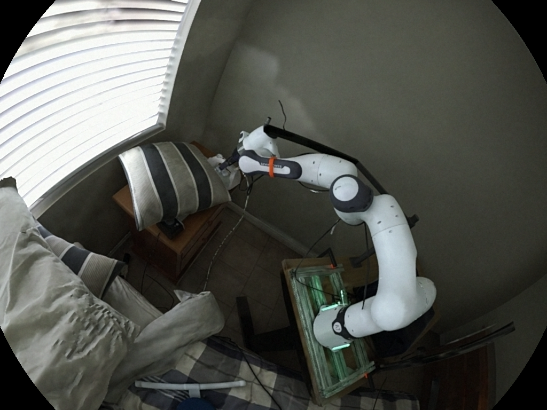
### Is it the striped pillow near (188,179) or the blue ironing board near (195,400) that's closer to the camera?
The blue ironing board

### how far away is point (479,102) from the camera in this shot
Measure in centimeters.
63.3 centimeters

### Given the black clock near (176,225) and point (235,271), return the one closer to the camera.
The black clock near (176,225)

